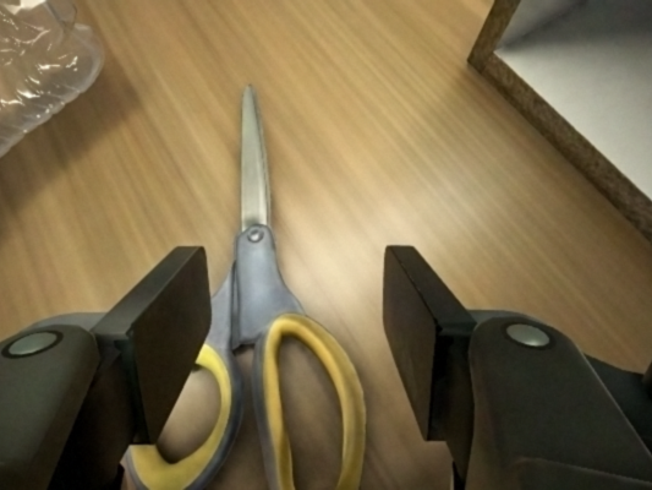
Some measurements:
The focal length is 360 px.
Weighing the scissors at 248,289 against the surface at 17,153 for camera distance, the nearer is the scissors at 248,289.
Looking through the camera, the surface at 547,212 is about 18.0 centimetres away.
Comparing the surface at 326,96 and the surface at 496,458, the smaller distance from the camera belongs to the surface at 496,458.
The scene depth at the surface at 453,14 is 22.5 centimetres.
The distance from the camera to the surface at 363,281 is 16.6 centimetres.
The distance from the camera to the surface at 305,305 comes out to 16.1 centimetres.
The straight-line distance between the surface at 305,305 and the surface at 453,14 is 19.9 centimetres.
